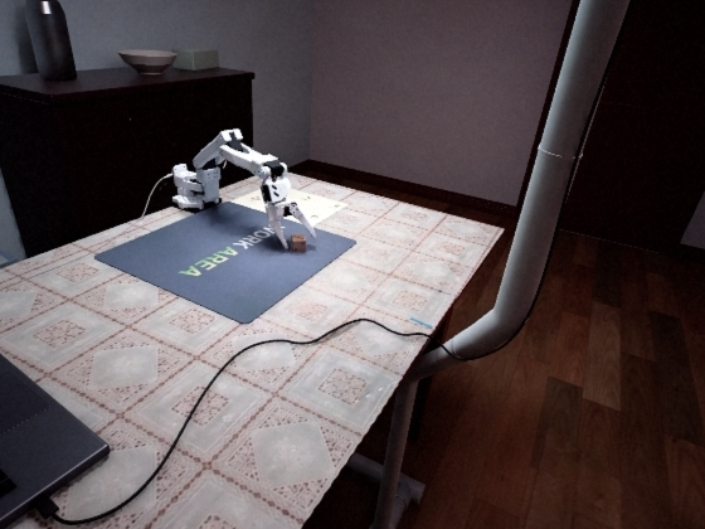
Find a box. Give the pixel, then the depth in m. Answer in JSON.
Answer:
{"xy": [198, 62], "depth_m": 2.210}

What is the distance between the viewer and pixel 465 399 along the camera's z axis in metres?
1.71

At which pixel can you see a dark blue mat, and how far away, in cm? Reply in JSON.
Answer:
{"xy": [229, 270], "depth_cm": 91.2}

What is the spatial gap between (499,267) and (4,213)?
7.911 feet

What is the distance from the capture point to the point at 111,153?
5.703ft

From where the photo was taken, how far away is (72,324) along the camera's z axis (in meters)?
0.73

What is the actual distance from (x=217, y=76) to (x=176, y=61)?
26.0 cm

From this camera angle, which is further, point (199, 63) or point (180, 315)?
point (199, 63)

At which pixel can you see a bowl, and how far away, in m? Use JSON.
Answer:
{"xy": [146, 66], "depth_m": 1.938}

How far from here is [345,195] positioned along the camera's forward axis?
4.400 feet

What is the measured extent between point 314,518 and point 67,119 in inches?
58.94

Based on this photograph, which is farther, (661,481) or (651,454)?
(651,454)

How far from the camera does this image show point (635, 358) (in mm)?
2024

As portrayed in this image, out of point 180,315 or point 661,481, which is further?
point 661,481

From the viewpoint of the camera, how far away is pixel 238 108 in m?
2.31

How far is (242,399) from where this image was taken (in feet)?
2.03

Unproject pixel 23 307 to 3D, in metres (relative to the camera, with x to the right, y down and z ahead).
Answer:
(-0.547, 0.072, 0.754)

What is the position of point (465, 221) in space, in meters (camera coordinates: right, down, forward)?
(0.299, -0.115, 1.245)

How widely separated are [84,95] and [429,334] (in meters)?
1.48

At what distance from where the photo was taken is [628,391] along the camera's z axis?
6.017ft

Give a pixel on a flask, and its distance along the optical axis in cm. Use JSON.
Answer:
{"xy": [48, 25], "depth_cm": 160.8}
